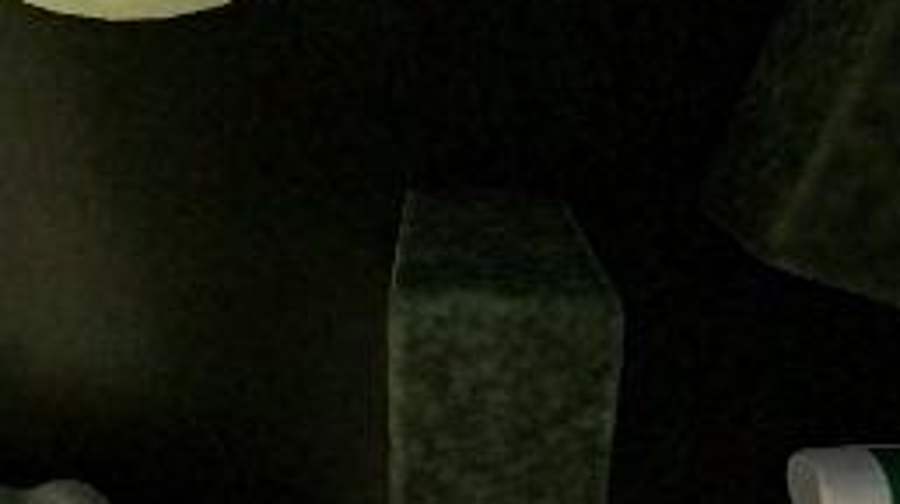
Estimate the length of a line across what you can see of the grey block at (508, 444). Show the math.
Real size ≈ 3.0 cm
Edge pixels: (388, 444), (611, 444)
Size in pixels = 611 - 388 = 223 px
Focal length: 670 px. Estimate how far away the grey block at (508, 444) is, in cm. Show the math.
Distance = focal length · real size / size in pixels = 670 · 3.0 / 223 = 9.0 cm
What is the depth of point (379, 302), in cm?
14.3
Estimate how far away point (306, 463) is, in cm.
15.6
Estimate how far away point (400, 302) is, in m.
0.086
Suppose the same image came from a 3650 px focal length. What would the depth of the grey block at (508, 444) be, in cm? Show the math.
Distance = focal length · real size / size in pixels = 3650 · 3.0 / 223 = 49.1 cm
